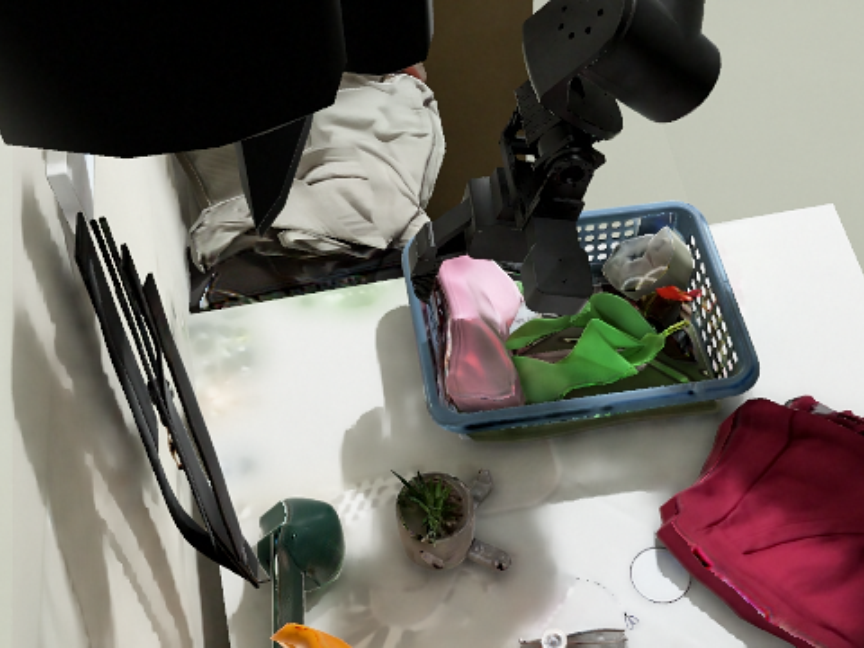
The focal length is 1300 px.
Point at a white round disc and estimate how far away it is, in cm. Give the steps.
Position in the image: (668, 573)
Edges: (637, 554), (680, 597)
Apparent size = sqrt((680 - 637)^2 + (597 - 554)^2) = 61 px
Real size ≈ 5.1 cm
Distance from the camera = focal length * real size / apparent size = 1300 * 5.1 / 61 = 108.7 cm
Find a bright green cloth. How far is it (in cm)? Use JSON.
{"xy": [623, 321], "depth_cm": 118.7}
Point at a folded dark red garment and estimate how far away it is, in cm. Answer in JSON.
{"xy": [798, 560], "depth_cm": 108.8}
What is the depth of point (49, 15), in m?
0.502
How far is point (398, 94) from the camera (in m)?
1.555
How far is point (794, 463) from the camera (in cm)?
113.6
